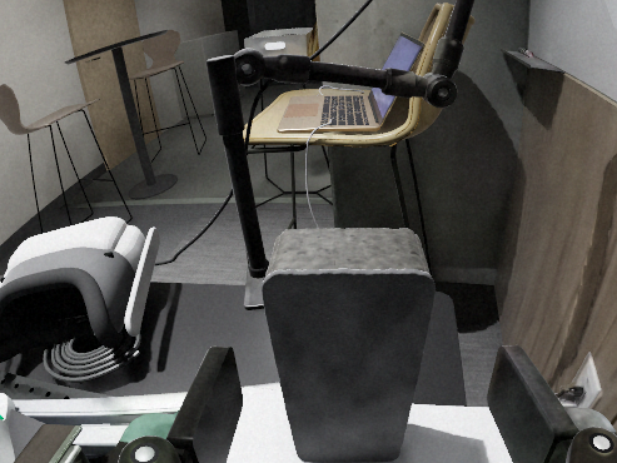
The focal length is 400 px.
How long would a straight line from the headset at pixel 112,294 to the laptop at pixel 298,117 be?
66.2 cm.

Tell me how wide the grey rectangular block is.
5.2 cm.

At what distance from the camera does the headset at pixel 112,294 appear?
30.2 cm.

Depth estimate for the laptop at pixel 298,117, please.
83.5 cm.

